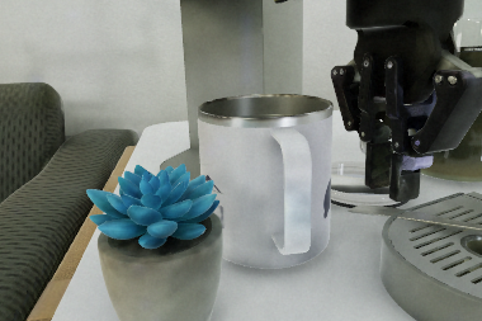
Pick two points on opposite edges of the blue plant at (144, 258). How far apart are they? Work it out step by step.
Real span ~ 5.6 cm
Endpoints: (101, 269), (223, 241)
Span in the image = sqrt((223 - 101)**2 + (269 - 241)**2) = 125 px
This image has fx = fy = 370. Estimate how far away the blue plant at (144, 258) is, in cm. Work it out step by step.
Distance = focal length * real span / span in the image = 370 * 5.6 / 125 = 16.6 cm
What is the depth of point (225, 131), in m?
0.216
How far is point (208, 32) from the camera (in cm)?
44.2
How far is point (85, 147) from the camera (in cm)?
72.2
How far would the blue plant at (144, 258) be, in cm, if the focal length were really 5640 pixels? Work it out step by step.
Distance = focal length * real span / span in the image = 5640 * 5.6 / 125 = 252.7 cm
